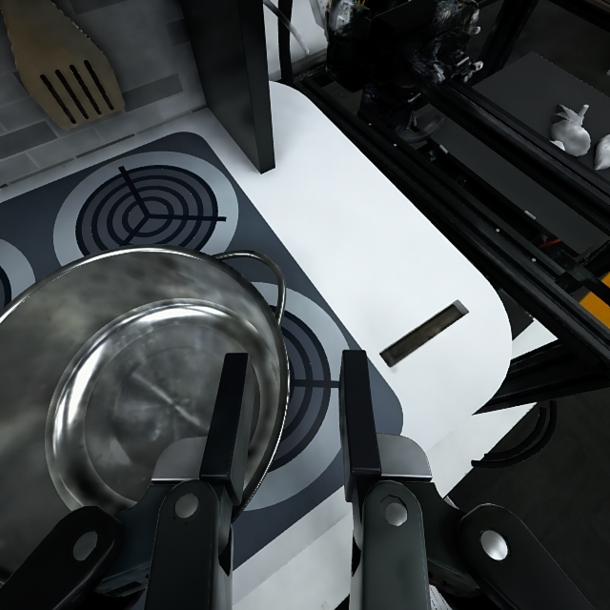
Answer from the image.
The side of the gripper that the wooden spatula is on is the left.
Relative to the gripper, pixel (318, 382) is on the right.
The wooden spatula lies at roughly 17 centimetres from the camera.
The lateral shift required before the jaws line up with pixel (325, 135) is 2 centimetres right.
